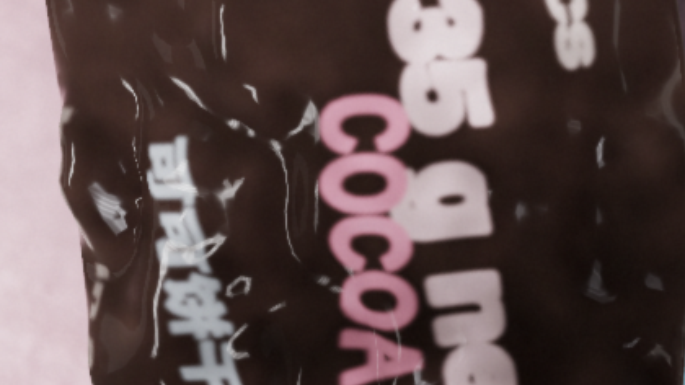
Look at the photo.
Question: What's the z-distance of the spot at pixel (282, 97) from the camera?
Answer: 4.7 inches or so.

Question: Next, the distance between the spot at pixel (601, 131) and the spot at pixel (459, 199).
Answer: Best guess: 0.8 inches.

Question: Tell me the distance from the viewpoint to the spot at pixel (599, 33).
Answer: 4.6 inches, roughly.

